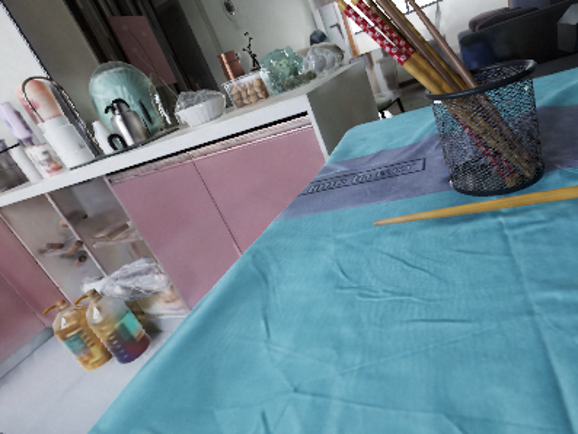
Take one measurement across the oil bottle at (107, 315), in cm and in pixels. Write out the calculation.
Actual span ≈ 35.7 cm
Endpoints: (88, 291), (139, 355)
Span in pixels = √((139 - 88)² + (355 - 291)²) = 82 px
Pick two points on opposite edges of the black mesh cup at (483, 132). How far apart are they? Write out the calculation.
Actual span ≈ 8.9 cm
Endpoints: (442, 143), (537, 119)
Span in pixels = √((537 - 442)² + (143 - 119)²) = 98 px
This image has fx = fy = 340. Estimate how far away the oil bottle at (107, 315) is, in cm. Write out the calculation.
Depth = focal length × actual span / span in pixels = 340 × 35.7 / 82 = 148.0 cm
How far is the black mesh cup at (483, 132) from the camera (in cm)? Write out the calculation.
Depth = focal length × actual span / span in pixels = 340 × 8.9 / 98 = 30.9 cm
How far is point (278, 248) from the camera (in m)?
0.352
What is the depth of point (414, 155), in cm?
46.6
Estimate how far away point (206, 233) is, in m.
1.184
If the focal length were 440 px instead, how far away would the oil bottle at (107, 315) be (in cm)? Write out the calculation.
Depth = focal length × actual span / span in pixels = 440 × 35.7 / 82 = 191.6 cm
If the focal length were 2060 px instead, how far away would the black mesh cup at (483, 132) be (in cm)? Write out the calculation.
Depth = focal length × actual span / span in pixels = 2060 × 8.9 / 98 = 187.1 cm
